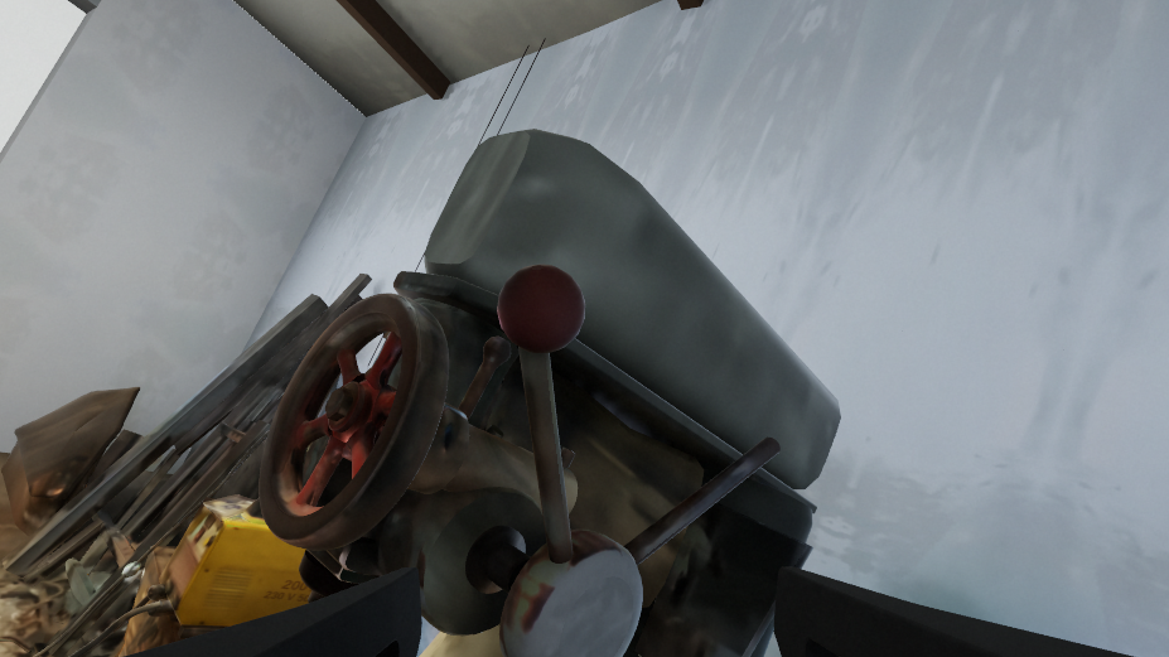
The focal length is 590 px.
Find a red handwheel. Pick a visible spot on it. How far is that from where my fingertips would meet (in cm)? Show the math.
Where the fingertips would meet: at (598, 598), depth: about 11.4 cm
Red handwheel: at (389, 441), depth: about 26.0 cm
Ahead = object depth - fingertip depth = 26.0 - 11.4 = 14.6 cm
Right of the fingertips: about -8.5 cm
Down from the fingertips: about -1.6 cm
Total distance = sqrt(ahead^2 + right^2 + down^2) = sqrt(14.6^2 + (-8.5)^2 + (-1.6)^2) = 17.0 cm
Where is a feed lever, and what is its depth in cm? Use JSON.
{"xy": [550, 643], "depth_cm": 32.1}
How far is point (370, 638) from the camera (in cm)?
8.7
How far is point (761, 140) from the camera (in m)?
1.341
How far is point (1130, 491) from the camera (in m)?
0.711
